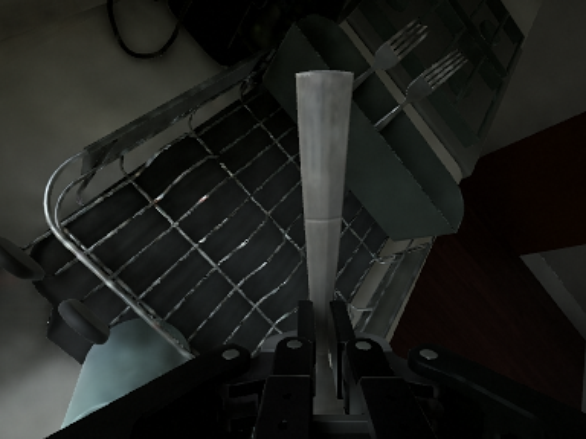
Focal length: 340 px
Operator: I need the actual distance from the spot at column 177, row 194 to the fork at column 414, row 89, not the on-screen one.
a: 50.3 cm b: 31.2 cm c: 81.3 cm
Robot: b
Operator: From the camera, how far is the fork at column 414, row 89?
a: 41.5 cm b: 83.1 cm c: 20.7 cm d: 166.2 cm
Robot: a
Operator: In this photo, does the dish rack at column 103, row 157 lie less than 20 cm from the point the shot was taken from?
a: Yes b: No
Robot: b
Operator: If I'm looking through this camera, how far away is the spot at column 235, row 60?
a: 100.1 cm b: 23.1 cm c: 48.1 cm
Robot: c
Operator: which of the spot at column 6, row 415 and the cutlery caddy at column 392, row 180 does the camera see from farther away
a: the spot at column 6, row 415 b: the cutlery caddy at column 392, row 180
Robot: b
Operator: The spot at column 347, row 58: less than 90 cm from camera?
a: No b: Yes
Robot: b
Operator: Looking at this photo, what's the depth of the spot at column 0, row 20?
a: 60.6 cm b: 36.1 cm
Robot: b
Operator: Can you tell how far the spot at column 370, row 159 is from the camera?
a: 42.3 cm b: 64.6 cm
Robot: a
